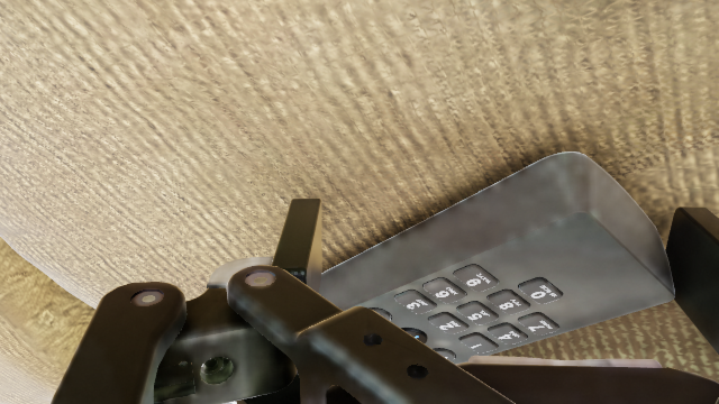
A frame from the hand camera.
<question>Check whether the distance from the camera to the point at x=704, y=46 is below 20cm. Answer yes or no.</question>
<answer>Yes.</answer>
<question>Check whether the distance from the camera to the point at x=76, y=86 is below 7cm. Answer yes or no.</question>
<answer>No.</answer>
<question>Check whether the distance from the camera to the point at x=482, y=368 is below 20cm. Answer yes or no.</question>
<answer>Yes.</answer>
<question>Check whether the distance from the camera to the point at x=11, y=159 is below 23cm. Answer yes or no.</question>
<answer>Yes.</answer>
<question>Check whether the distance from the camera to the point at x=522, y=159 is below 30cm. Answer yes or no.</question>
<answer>Yes.</answer>
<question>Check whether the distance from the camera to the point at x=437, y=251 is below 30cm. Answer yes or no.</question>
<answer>Yes.</answer>
